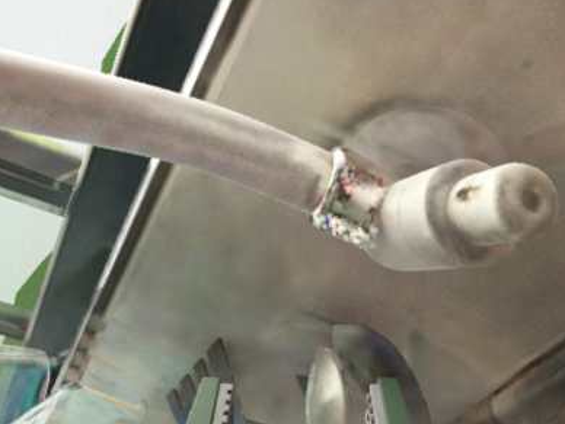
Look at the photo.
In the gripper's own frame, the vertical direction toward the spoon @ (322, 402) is down.
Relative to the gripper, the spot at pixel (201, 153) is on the left.
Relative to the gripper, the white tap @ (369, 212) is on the right.
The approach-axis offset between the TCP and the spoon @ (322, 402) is 0.07 meters.
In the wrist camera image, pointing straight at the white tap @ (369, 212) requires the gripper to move up.
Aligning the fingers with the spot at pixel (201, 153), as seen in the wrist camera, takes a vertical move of 0.06 meters up.
